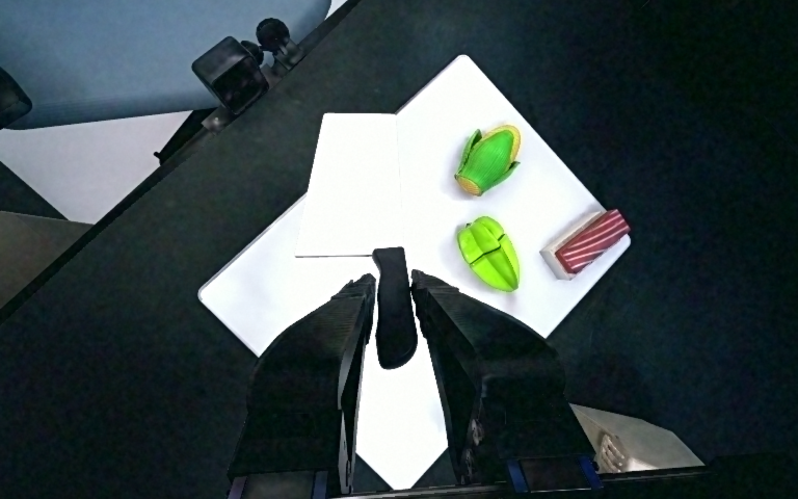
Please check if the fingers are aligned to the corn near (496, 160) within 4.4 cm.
no

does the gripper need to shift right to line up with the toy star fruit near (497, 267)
yes

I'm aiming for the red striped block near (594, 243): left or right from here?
right

